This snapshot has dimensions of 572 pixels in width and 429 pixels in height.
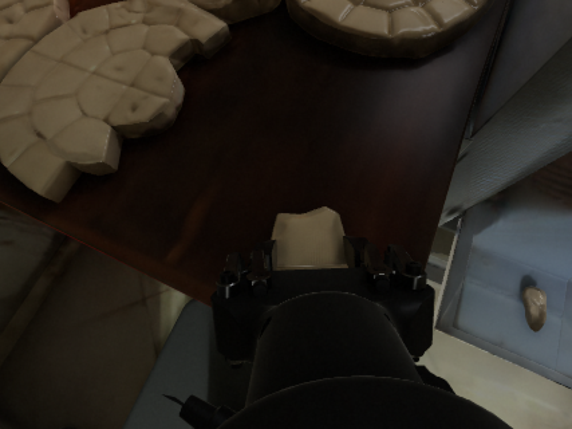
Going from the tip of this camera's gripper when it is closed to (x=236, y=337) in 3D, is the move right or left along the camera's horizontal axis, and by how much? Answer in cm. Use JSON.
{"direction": "left", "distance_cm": 3.8}

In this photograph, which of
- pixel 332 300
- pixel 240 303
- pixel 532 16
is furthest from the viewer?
pixel 532 16

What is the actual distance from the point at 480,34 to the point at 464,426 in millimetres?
424

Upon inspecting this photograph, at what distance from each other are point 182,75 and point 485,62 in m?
0.339

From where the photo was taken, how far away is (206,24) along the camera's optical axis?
326 mm

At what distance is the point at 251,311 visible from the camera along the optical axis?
0.108 meters

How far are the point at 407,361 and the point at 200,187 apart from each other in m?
0.253

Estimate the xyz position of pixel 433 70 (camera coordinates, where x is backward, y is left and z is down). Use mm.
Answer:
(-316, -162, -159)

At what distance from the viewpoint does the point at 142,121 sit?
286 millimetres

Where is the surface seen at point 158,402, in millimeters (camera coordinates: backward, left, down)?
(-761, 337, 497)

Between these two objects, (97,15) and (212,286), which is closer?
(212,286)

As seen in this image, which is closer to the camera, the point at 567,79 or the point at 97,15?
the point at 567,79

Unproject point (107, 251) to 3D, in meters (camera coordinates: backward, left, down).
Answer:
(-0.270, 0.167, 0.034)

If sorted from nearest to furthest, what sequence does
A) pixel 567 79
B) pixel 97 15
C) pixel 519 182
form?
pixel 567 79 < pixel 97 15 < pixel 519 182

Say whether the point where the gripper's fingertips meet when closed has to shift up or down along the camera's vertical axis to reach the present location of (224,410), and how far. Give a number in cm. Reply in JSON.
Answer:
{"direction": "down", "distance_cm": 2.8}

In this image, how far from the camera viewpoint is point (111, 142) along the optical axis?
0.287 meters

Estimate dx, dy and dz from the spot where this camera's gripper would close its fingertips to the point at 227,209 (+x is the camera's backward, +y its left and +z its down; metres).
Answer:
(-0.041, 0.076, -0.026)

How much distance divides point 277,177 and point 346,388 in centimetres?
25.1

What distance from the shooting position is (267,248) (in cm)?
18.8

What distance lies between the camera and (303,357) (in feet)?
0.213

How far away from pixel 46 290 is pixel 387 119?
4.481 ft

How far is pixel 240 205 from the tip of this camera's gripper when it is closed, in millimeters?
81

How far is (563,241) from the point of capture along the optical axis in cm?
55.4

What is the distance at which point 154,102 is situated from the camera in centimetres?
29.2

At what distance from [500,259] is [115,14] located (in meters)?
0.755

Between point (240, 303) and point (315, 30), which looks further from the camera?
point (315, 30)

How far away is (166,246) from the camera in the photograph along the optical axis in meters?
0.268
